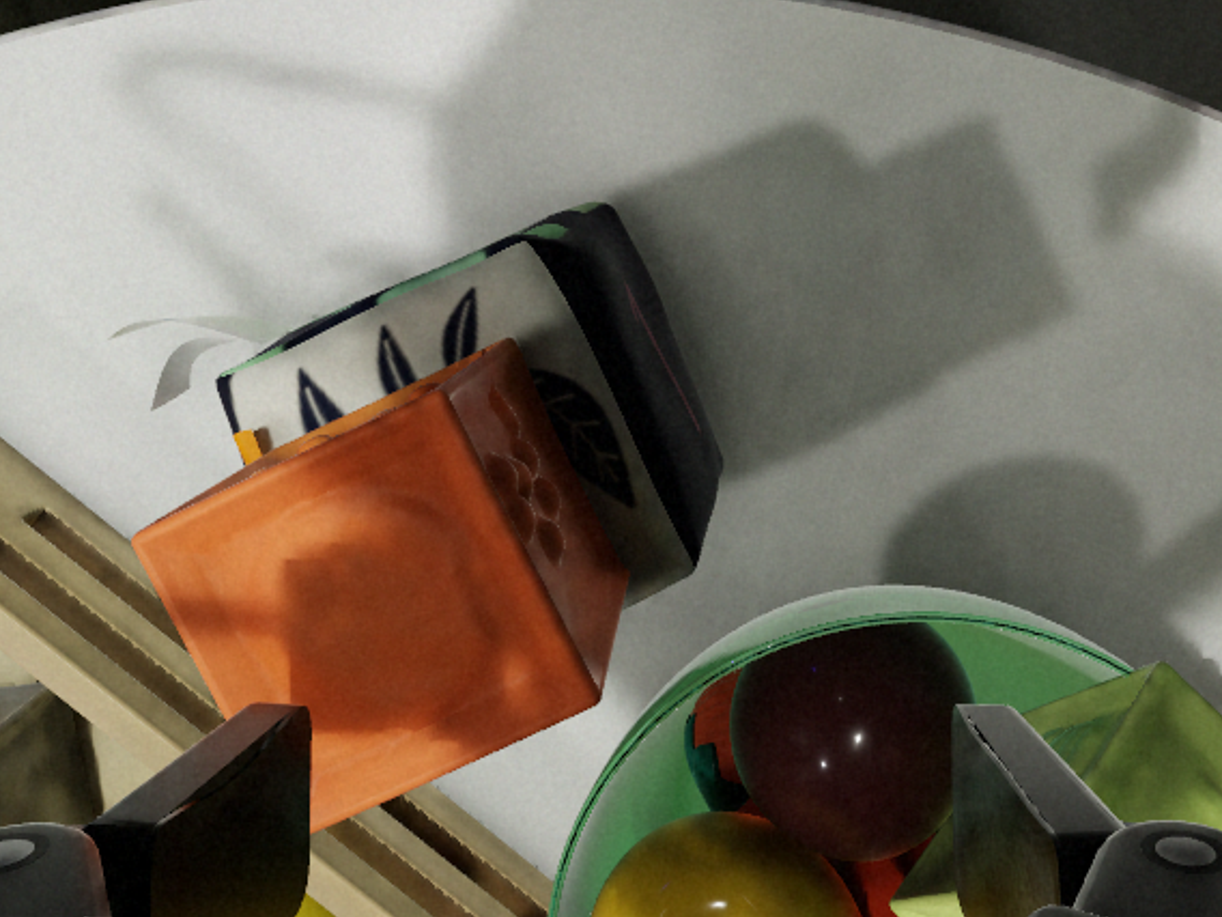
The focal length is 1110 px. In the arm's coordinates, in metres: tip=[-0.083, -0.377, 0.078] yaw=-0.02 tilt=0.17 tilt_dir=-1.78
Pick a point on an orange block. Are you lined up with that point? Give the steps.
Orange block: at (455, 612)
Where the gripper would land: (668, 531)
Offset right in the picture ≈ -0.029 m
Offset up in the picture ≈ 0.004 m
Picture right, in the arm's axes = (cos(yaw), sin(yaw)) = (cos(-0.02), sin(-0.02)) = (1.000, -0.020)
Picture up, in the arm's axes = (-sin(yaw), cos(yaw)) = (0.020, 1.000)
Move = offset right × picture right + offset up × picture up = -0.029 × (1.000, -0.020) + 0.004 × (0.020, 1.000) = (-0.029, 0.005) m
Target = tip + move = (-0.083, -0.377) + (-0.029, 0.005) = (-0.112, -0.372) m
Distance to move = √((-0.029)² + 0.005²) = 0.029 m
Lined up (within 0.02 m)? 0.029 ≥ 0.02, so no
